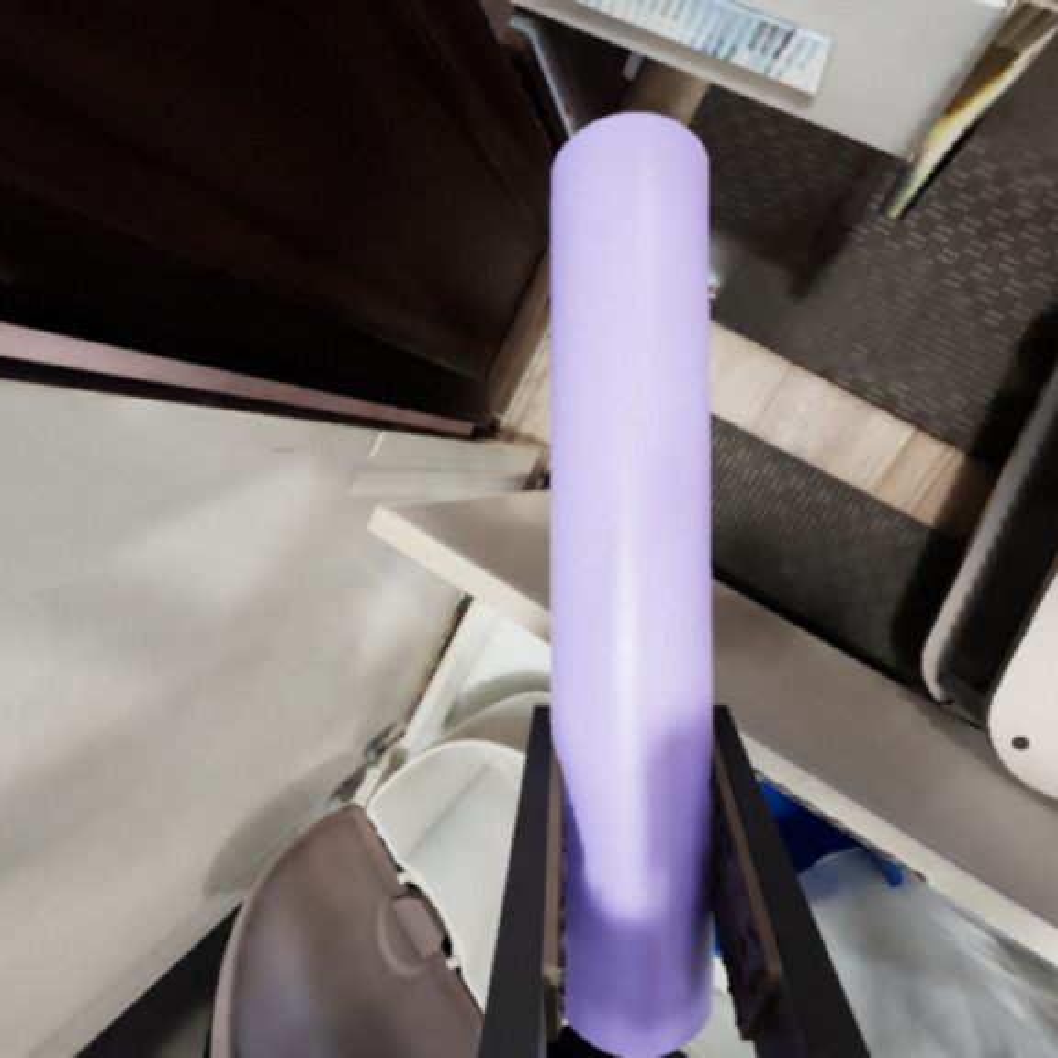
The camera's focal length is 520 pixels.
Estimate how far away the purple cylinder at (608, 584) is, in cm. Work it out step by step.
True span ~ 3.1 cm
Edge pixels: (551, 585), (710, 584)
Span in pixels = sqrt((710 - 551)**2 + (585 - 584)**2) = 159 px
Distance from the camera = focal length * true span / span in pixels = 520 * 3.1 / 159 = 10.1 cm
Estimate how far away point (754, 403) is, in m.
0.727
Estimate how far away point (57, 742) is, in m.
0.237
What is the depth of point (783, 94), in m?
0.336
